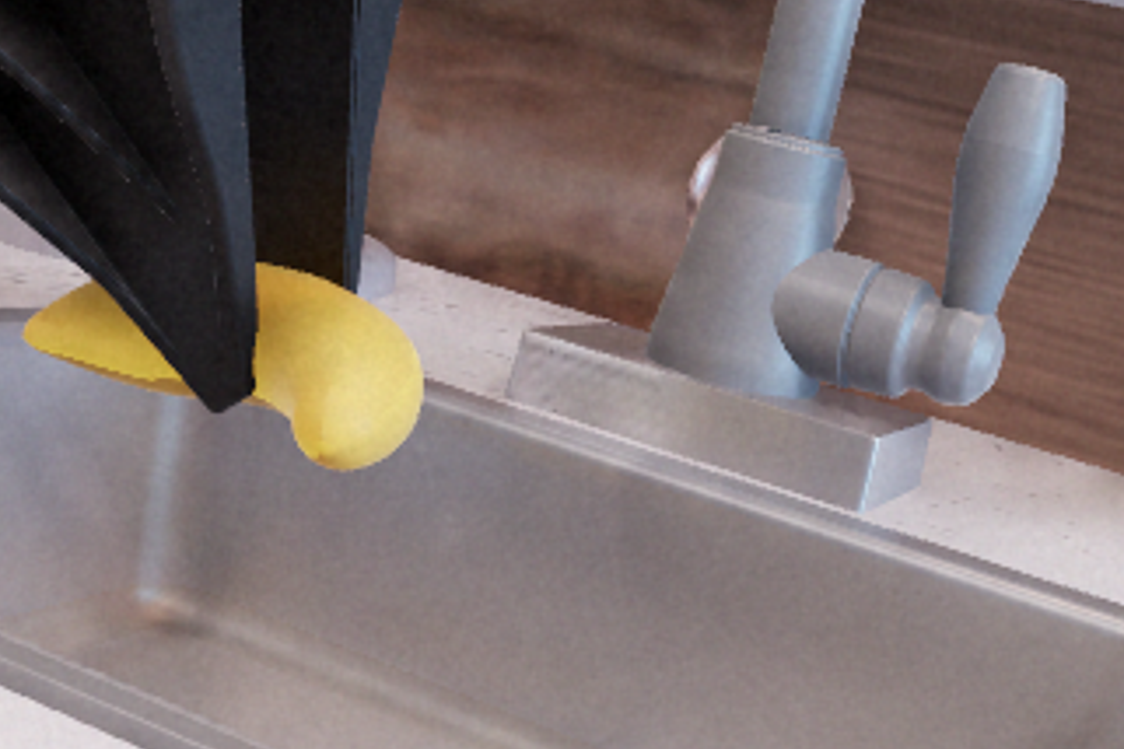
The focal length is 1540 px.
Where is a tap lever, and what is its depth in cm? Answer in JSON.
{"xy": [989, 173], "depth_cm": 33.4}
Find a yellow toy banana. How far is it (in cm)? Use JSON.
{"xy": [376, 393], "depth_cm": 24.0}
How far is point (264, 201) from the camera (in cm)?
28.2
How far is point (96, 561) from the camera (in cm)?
34.5
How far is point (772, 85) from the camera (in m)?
0.352
